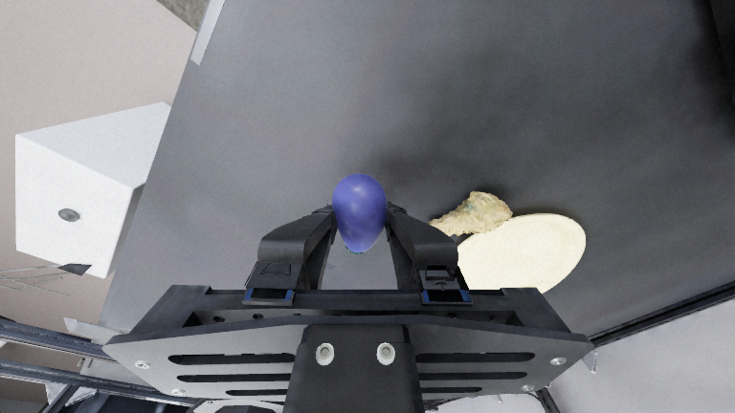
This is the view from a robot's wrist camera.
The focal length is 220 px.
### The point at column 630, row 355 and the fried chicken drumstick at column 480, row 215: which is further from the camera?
point at column 630, row 355

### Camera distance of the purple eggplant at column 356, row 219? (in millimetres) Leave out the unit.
138

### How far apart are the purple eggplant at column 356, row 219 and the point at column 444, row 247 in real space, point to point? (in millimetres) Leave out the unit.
59

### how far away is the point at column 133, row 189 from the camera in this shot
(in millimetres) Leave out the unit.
562

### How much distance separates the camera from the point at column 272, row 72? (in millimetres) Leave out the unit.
171

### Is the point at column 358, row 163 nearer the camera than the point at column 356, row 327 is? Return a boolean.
false

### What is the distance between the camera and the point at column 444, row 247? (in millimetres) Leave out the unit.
95

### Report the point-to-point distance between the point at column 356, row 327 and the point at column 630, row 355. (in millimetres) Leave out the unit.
659

